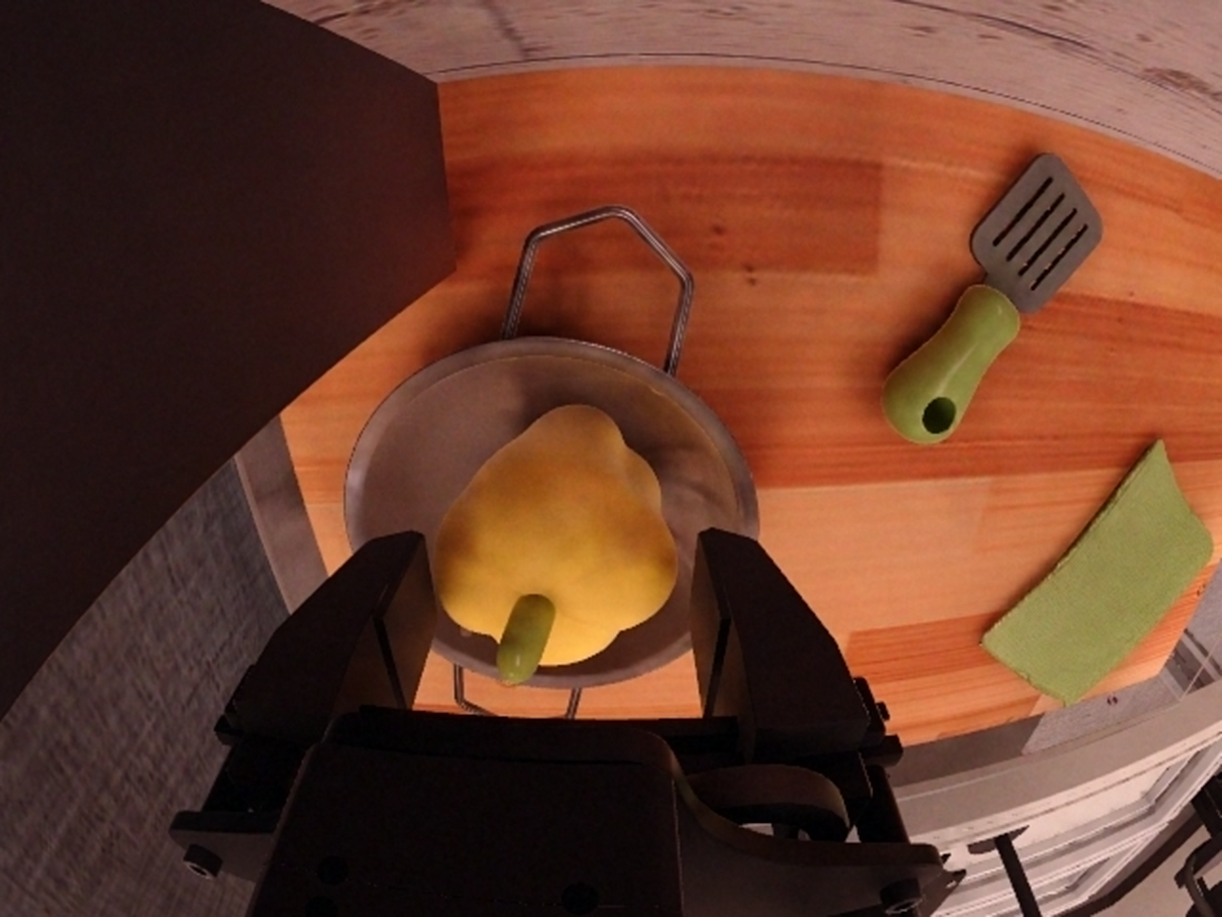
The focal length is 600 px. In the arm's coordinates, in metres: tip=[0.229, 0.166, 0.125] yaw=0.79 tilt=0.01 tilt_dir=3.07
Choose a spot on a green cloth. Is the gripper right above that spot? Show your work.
Green cloth: at (1047, 631)
Where the gripper would land: (575, 472)
Offset right in the picture ≈ 0.186 m
Offset up in the picture ≈ -0.075 m
Picture right, in the arm's axes = (cos(yaw), sin(yaw)) = (cos(0.79), sin(0.79)) = (0.704, 0.710)
Picture up, in the arm's axes = (-sin(yaw), cos(yaw)) = (-0.710, 0.704)
Move = offset right × picture right + offset up × picture up = 0.186 × (0.704, 0.710) + (-0.075) × (-0.710, 0.704) = (0.184, 0.079) m
New position = tip + move = (0.229, 0.166) + (0.184, 0.079) = (0.413, 0.245) m
Distance to move = √(0.184² + 0.079²) = 0.200 m
Lined up (within 0.02 m)? 0.200 ≥ 0.02, so no
